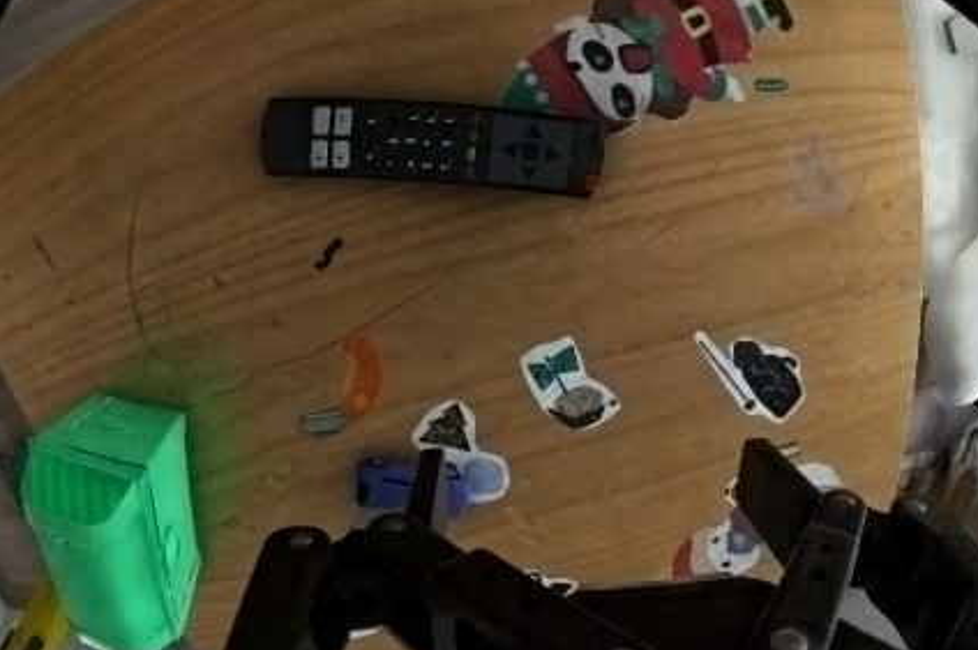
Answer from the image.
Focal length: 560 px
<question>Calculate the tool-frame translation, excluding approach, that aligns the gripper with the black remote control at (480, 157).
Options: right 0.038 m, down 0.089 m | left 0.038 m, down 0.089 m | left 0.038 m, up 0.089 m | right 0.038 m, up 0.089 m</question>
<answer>left 0.038 m, up 0.089 m</answer>
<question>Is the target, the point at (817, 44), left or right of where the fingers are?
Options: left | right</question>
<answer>right</answer>
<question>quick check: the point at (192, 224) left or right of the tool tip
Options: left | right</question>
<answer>left</answer>
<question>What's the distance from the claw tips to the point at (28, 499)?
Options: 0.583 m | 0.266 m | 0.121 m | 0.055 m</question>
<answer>0.266 m</answer>
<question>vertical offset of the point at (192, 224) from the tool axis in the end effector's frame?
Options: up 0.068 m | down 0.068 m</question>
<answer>up 0.068 m</answer>
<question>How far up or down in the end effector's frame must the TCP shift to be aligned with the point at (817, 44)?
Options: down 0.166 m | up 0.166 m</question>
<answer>up 0.166 m</answer>
